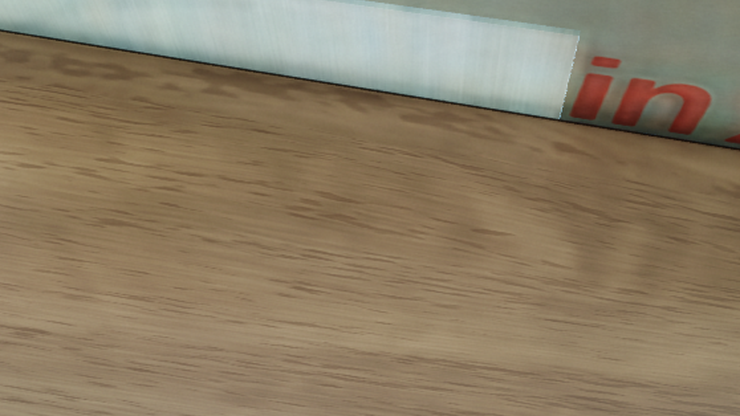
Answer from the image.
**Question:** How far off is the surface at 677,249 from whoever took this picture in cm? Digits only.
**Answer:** 28.9

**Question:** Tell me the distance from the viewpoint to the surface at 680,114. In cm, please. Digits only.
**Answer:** 29.7

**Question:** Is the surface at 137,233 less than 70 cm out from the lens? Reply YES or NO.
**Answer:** YES

